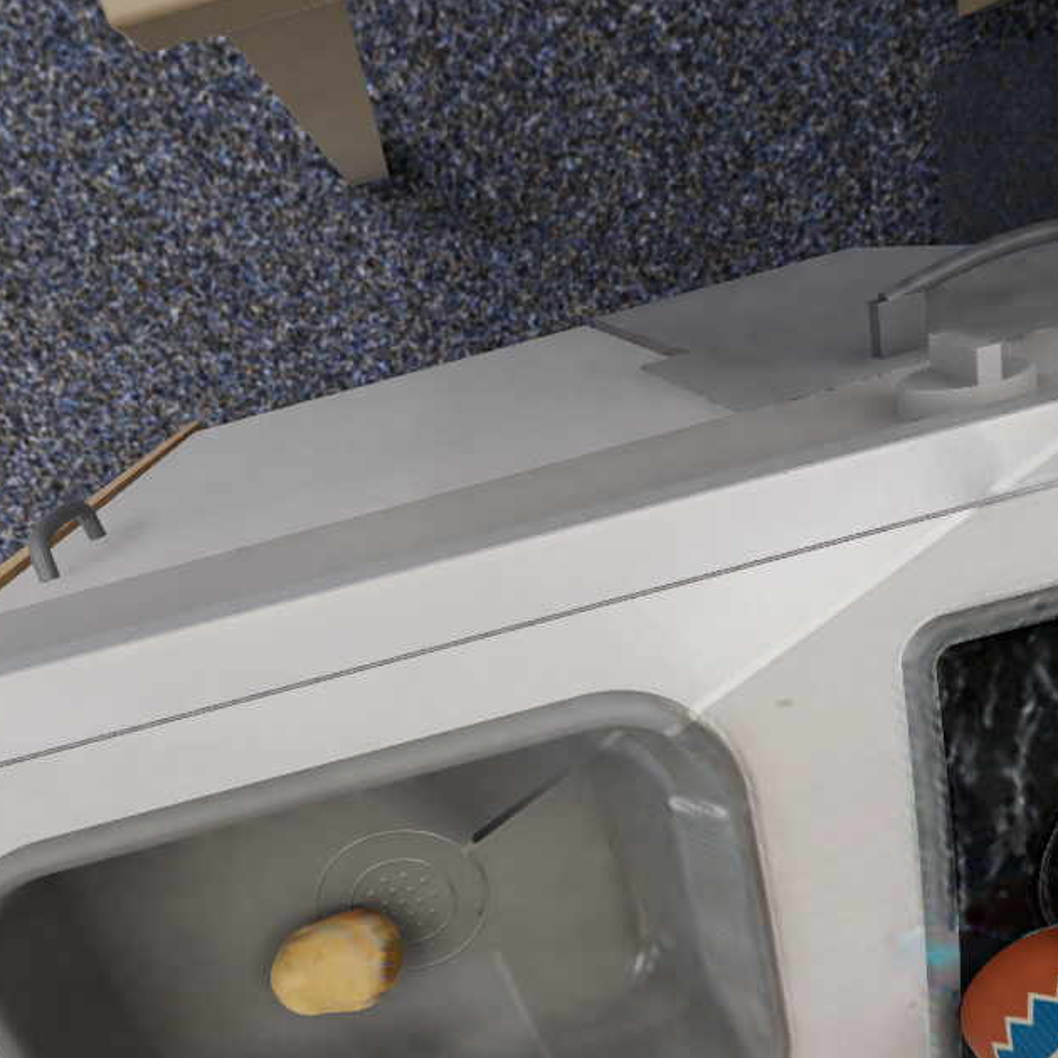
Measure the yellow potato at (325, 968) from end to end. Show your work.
Physical span ~ 4.9 cm
Endpoints: (272, 987), (403, 943)
Span in the image = sqrt((403 - 272)**2 + (987 - 943)**2) = 138 px
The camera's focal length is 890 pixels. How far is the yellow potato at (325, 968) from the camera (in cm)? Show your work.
Distance = focal length * physical span / span in the image = 890 * 4.9 / 138 = 31.6 cm
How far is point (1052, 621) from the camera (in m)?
0.25
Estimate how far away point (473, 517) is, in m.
0.28
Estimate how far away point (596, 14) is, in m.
0.65
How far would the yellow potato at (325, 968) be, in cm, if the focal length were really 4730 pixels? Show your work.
Distance = focal length * physical span / span in the image = 4730 * 4.9 / 138 = 167.9 cm
